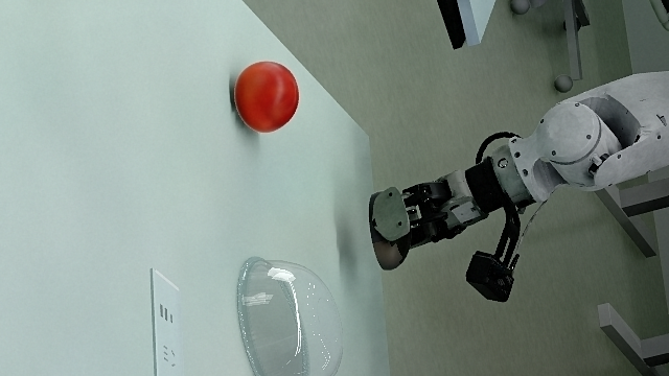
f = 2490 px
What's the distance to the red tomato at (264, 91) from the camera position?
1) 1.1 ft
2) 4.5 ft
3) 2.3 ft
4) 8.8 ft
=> 4
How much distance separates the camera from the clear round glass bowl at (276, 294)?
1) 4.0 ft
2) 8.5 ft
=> 2
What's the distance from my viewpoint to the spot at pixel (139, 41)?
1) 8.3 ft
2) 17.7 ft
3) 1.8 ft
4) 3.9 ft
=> 1
